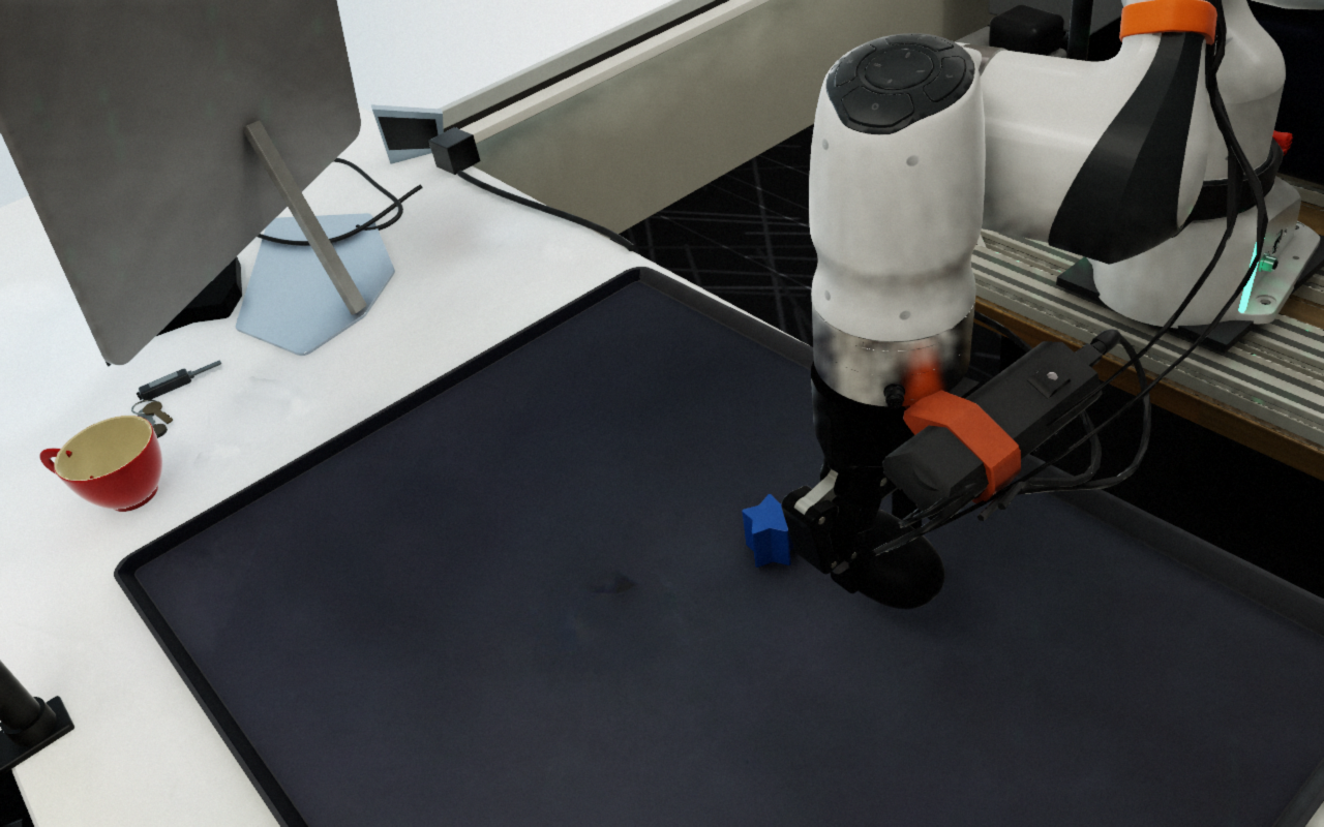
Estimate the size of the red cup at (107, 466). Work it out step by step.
Real size ≈ 9.0 cm
Endpoints: (88, 427), (129, 510)
Size in the image = √((129 − 88)² + (510 − 427)²) = 93 px
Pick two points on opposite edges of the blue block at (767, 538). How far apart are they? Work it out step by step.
Real size ≈ 4.7 cm
Endpoints: (757, 505), (775, 562)
Size in the image = √((775 − 757)² + (562 − 505)²) = 60 px
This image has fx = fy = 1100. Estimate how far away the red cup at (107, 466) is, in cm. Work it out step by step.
Depth = focal length × real size / size in the image = 1100 × 9.0 / 93 = 106.5 cm
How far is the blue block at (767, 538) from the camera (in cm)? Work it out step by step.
Depth = focal length × real size / size in the image = 1100 × 4.7 / 60 = 86.2 cm
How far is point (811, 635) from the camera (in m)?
0.808
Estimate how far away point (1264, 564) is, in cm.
143.9
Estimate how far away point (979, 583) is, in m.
0.821
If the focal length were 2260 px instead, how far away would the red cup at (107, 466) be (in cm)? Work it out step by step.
Depth = focal length × real size / size in the image = 2260 × 9.0 / 93 = 218.7 cm
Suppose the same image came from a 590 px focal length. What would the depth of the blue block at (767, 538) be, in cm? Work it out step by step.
Depth = focal length × real size / size in the image = 590 × 4.7 / 60 = 46.2 cm
